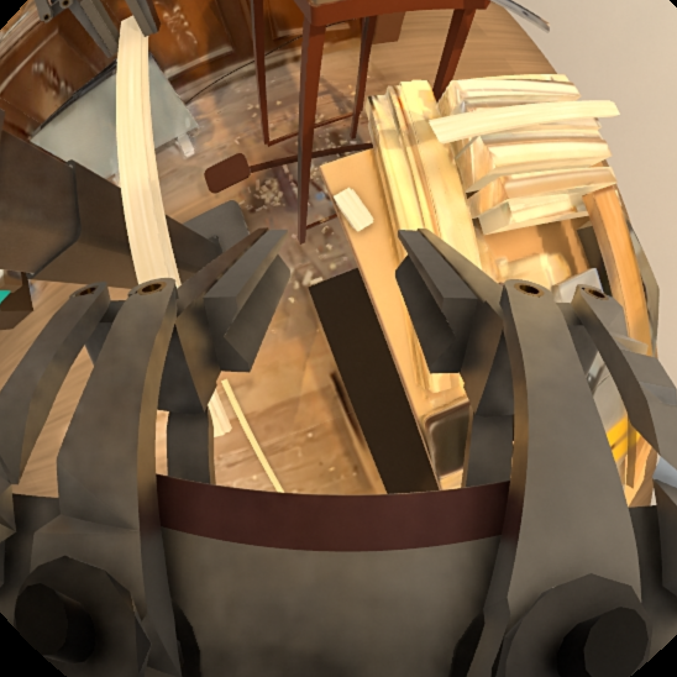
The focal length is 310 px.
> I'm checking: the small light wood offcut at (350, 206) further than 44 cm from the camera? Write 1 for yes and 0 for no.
0
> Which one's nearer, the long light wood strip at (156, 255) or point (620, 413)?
The long light wood strip at (156, 255).
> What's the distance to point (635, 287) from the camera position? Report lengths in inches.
I'd say 9.7 in.
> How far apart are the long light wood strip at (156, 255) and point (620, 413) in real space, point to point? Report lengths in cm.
They're about 51.4 cm apart.
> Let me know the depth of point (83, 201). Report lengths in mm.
About 343 mm.
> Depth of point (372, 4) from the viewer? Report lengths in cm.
Point (372, 4) sits about 19.9 cm away.
